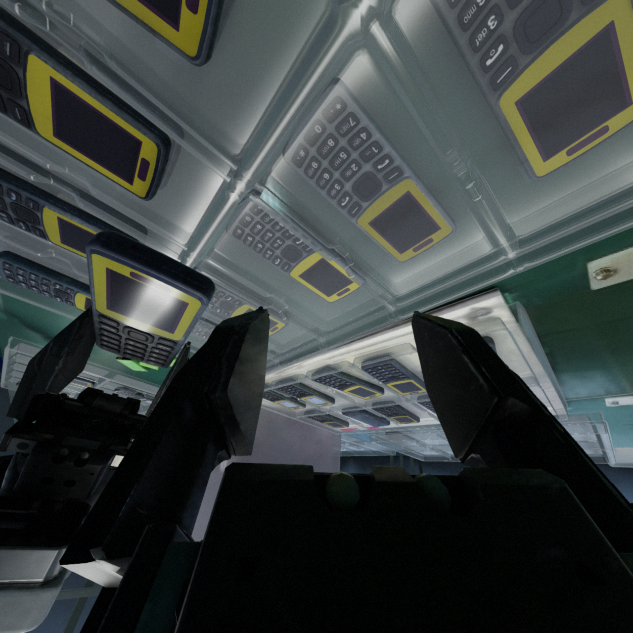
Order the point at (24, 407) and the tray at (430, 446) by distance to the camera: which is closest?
point at (24, 407)
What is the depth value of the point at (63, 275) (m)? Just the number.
0.255
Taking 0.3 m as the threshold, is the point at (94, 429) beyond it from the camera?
Nope.
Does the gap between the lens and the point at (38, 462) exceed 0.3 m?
Nope.
